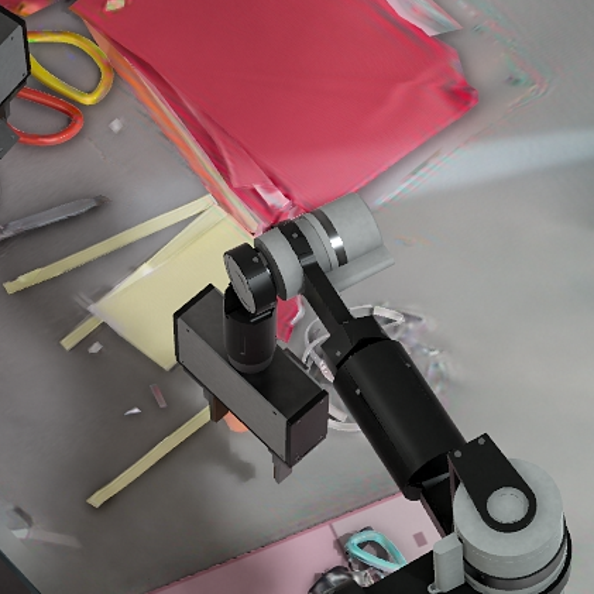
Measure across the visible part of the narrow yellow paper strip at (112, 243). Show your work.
Physical size ≈ 20.9 cm
Opposite edges: (7, 289), (214, 199)
Size in the image = √((214 - 7)² + (289 - 199)²) = 226 px
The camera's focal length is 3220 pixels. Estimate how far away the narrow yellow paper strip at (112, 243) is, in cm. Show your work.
Distance = focal length × physical size / size in the image = 3220 × 20.9 / 226 = 297.8 cm
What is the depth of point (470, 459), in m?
2.287
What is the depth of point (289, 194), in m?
2.965
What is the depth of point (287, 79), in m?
3.023
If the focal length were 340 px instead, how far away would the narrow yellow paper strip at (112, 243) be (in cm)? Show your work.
Distance = focal length × physical size / size in the image = 340 × 20.9 / 226 = 31.4 cm
